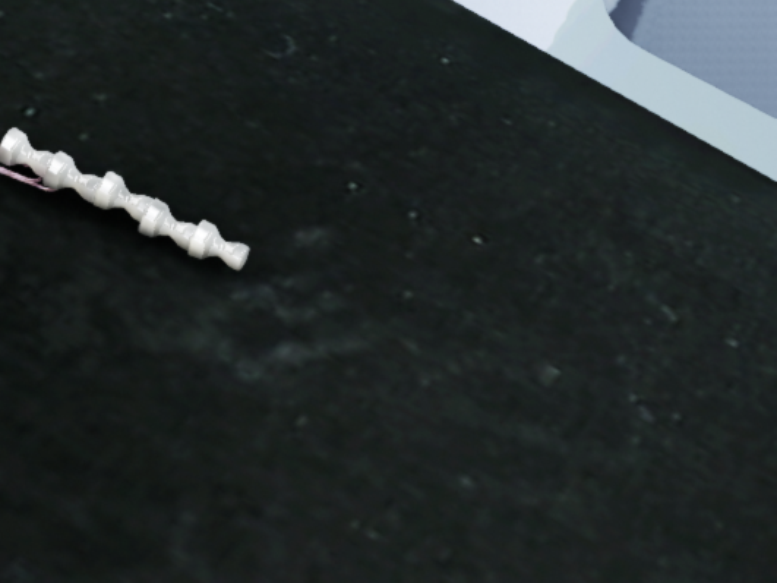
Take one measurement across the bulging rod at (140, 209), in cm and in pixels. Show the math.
Actual size: about 8.0 cm
Edge pixels: (1, 140), (245, 261)
Apparent size = sqrt((245 - 1)^2 + (261 - 140)^2) = 272 px
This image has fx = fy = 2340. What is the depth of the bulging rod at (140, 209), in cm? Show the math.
Depth = focal length * actual size / apparent size = 2340 * 8.0 / 272 = 68.8 cm
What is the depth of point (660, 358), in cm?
67.8
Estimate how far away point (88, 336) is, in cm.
65.3
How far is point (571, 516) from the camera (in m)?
0.634
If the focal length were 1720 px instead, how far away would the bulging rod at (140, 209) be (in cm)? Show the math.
Depth = focal length * actual size / apparent size = 1720 * 8.0 / 272 = 50.6 cm
